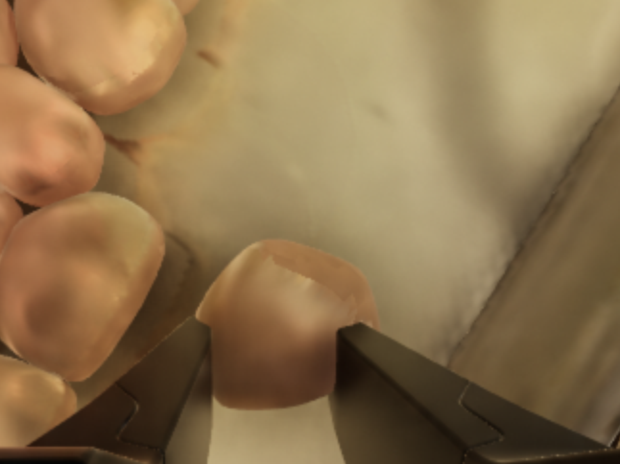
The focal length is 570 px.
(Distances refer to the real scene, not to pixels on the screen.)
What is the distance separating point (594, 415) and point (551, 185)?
65mm

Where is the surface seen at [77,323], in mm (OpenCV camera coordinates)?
(-45, 17, 104)

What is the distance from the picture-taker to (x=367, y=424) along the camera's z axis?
3.33 inches

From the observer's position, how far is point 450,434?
63 mm

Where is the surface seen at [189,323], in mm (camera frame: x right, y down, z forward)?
(-22, 16, 98)

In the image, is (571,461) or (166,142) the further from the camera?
(166,142)

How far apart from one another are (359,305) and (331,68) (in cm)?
7.1

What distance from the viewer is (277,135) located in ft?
0.469

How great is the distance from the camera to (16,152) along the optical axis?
4.05 inches

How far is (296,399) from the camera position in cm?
9.8

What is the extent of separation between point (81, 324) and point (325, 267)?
4.8cm

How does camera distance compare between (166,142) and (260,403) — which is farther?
(166,142)

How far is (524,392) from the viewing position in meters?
0.127

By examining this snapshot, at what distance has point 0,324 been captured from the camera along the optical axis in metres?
0.100

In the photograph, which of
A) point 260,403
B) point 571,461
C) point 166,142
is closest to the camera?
point 571,461

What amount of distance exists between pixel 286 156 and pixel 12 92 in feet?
0.208

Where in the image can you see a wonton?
[252,324]

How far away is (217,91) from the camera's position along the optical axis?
5.52 inches
